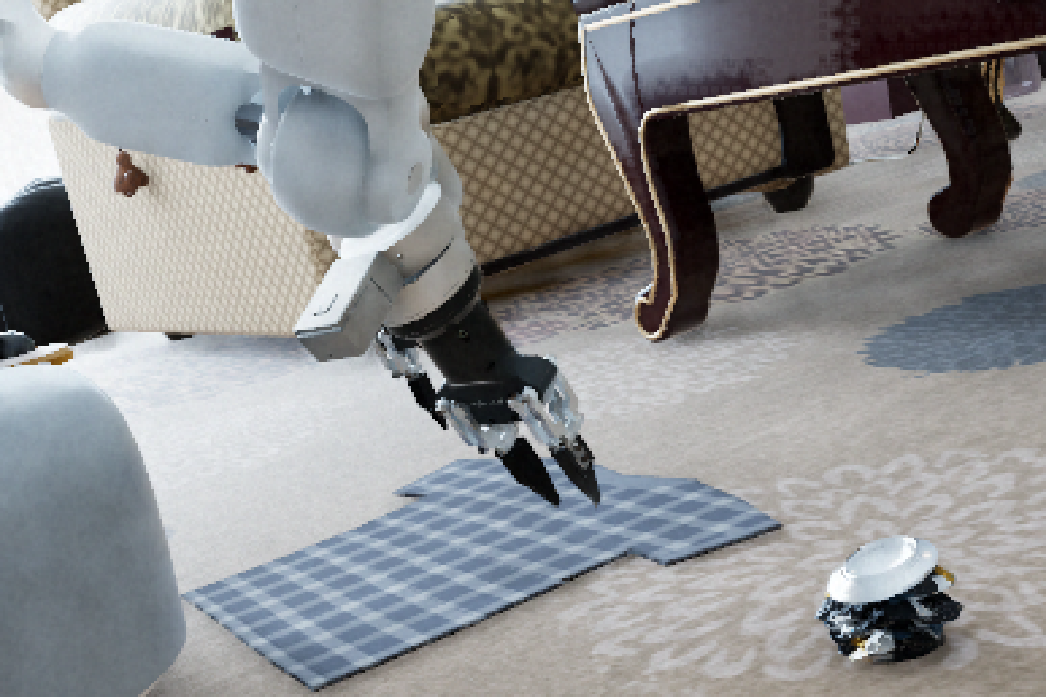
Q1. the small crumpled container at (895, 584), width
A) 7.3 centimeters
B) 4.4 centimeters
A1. A) 7.3 centimeters

